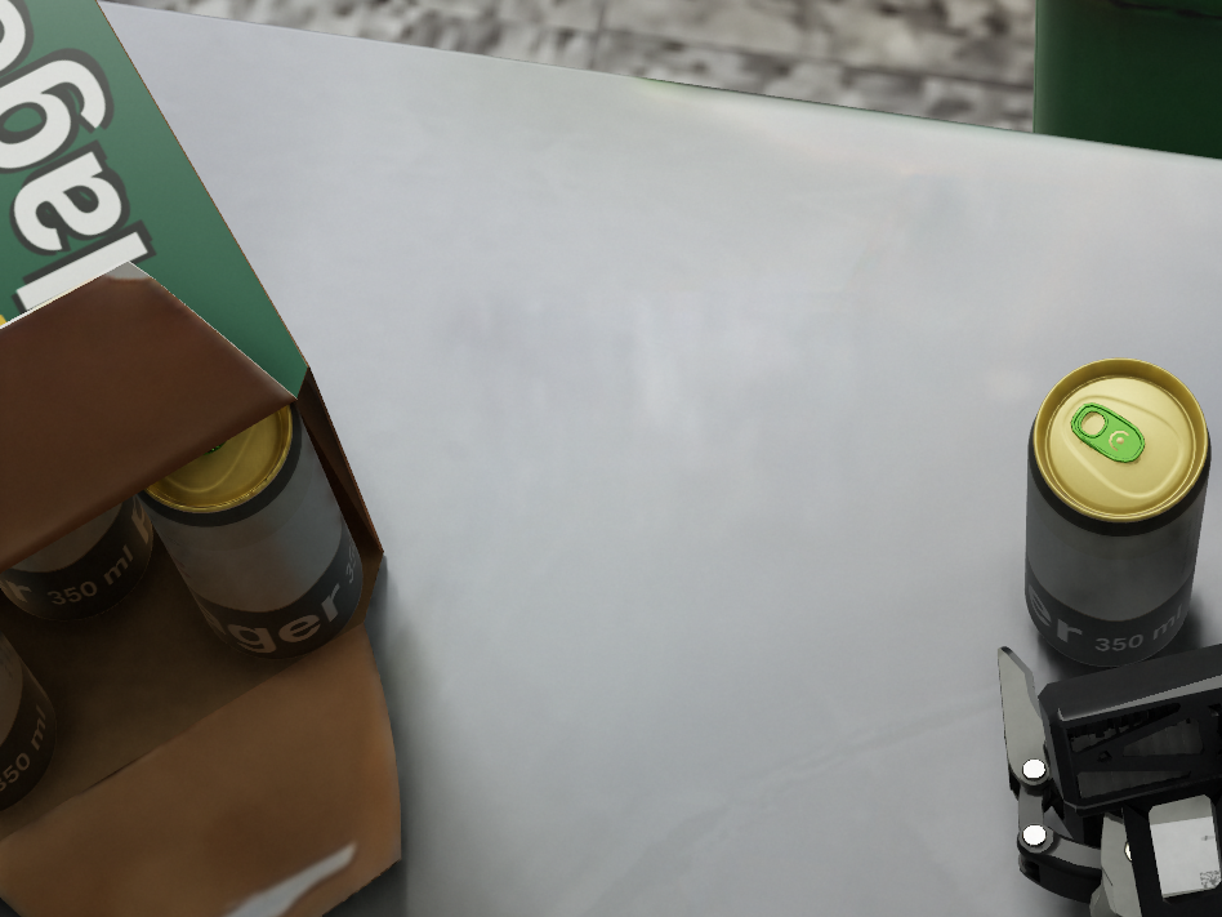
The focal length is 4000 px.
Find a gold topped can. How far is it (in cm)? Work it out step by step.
Pixel: (1102, 489)
Opposite edges: (1026, 509), (1202, 514)
Span in pixels = √((1202 - 1026)² + (514 - 509)²) = 176 px
Actual span ≈ 5.6 cm
Depth = focal length × actual span / span in pixels = 4000 × 5.6 / 176 = 127.3 cm
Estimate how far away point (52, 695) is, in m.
1.378
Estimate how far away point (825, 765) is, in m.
1.362
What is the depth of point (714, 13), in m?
2.396
